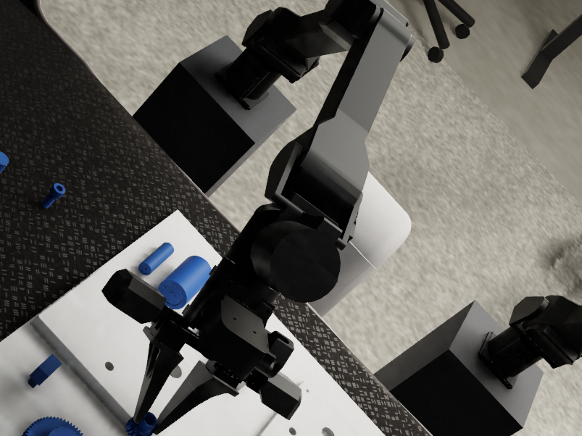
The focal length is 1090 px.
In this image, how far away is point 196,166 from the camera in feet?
4.67

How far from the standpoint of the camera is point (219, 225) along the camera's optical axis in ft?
4.03

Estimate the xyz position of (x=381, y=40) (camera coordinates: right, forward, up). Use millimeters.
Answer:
(83, 999, 162)

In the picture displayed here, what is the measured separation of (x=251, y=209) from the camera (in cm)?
268.8

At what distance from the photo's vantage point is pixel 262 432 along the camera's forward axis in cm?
105.1

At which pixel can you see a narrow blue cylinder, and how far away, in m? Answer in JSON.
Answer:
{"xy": [162, 253], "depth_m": 1.100}

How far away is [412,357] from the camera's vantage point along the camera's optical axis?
150.5cm

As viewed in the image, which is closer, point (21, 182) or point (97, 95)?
point (21, 182)

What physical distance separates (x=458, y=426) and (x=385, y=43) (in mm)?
621

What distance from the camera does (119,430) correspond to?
3.109 ft

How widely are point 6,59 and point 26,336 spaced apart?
35.2cm

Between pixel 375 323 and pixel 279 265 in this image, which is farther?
pixel 375 323

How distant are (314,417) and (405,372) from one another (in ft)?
1.22

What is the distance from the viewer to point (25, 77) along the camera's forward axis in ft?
3.80

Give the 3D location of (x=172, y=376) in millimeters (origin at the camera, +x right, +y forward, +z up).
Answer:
(-113, 1028, -150)

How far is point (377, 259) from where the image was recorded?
142.5 cm

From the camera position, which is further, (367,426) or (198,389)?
(367,426)

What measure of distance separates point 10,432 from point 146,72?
6.413 feet
